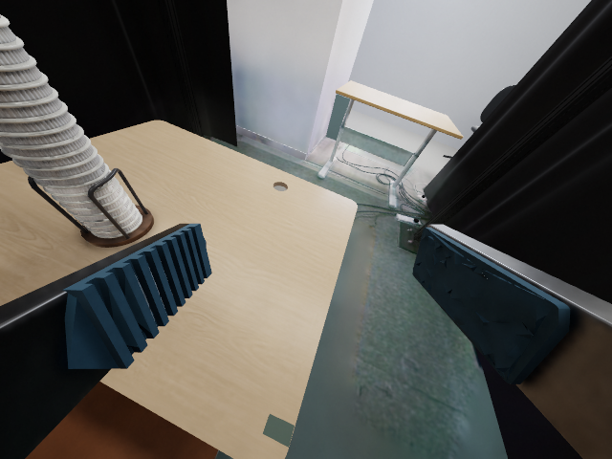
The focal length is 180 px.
From the spot at pixel (238, 189) to the cup holder near (94, 239) it is thirty centimetres.
From the spot at pixel (537, 134) to the spot at pixel (262, 215) it is one hundred thirty centimetres.
From the spot at pixel (539, 171) to the spot at pixel (123, 145) it is one hundred ninety-five centimetres.
From the spot at pixel (50, 225) to the spot at pixel (285, 348) it is fifty centimetres.
